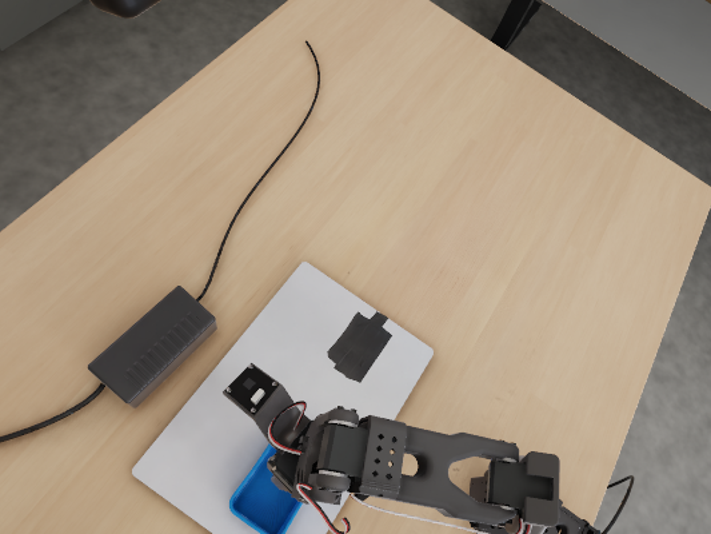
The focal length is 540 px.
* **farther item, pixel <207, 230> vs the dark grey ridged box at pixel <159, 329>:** Pixel <207, 230>.
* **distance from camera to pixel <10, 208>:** 143 cm.
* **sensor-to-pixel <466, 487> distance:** 61 cm.
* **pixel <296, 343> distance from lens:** 64 cm.
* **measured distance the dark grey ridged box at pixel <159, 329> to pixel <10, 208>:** 110 cm.
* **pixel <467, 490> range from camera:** 61 cm.
